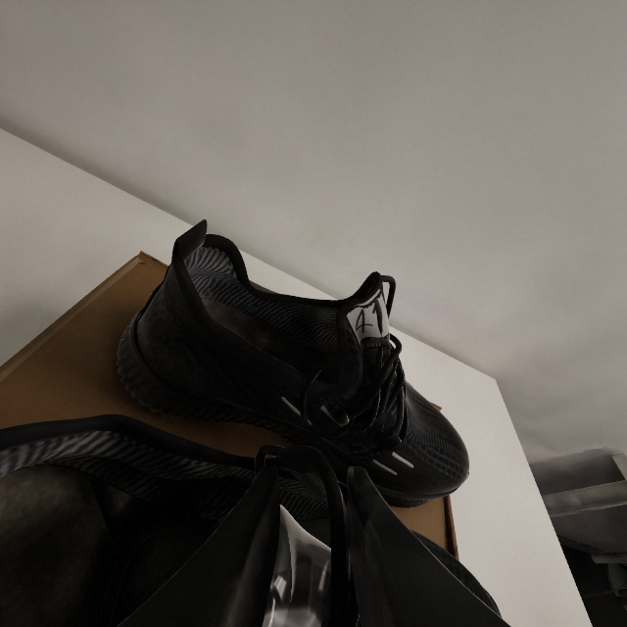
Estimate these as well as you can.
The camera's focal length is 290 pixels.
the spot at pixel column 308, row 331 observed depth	21.4 centimetres
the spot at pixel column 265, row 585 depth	7.4 centimetres
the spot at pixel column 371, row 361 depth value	16.3 centimetres
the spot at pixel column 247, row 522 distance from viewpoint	6.8 centimetres
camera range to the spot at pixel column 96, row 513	11.4 centimetres
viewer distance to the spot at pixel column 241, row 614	5.3 centimetres
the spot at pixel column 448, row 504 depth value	23.5 centimetres
